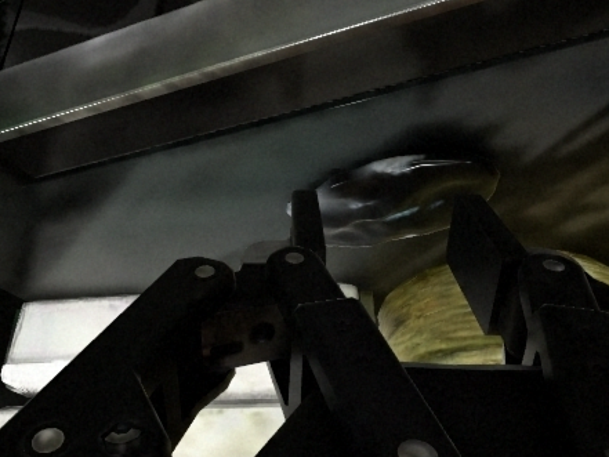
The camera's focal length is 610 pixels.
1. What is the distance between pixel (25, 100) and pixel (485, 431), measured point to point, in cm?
20.4 cm
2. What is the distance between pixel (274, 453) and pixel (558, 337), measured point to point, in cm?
4.9 cm
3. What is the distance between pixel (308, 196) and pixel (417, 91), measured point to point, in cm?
6.8 cm
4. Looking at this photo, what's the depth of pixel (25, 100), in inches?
8.8 in
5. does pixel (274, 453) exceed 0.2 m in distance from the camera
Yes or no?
no
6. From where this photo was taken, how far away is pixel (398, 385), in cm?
8.7 cm
